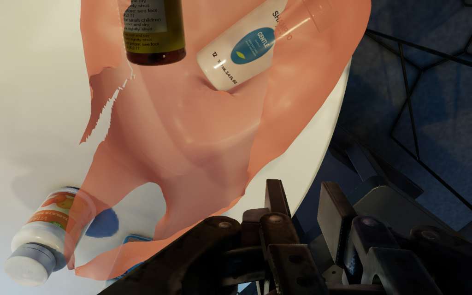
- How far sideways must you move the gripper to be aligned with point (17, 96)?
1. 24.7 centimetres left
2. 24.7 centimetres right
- 1
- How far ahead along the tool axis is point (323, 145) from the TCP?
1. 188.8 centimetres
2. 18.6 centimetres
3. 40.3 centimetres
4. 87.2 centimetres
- 2
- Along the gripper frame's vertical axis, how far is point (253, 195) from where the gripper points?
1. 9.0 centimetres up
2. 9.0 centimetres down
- 2
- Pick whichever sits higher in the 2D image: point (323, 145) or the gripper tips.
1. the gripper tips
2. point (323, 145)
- 2
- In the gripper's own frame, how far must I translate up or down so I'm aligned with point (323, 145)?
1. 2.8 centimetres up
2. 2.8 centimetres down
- 2
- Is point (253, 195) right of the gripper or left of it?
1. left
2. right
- 1
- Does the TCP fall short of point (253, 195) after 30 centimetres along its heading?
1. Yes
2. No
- 2
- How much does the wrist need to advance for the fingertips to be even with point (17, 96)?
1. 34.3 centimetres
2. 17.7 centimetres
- 2
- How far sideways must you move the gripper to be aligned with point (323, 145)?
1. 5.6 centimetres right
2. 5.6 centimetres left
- 1
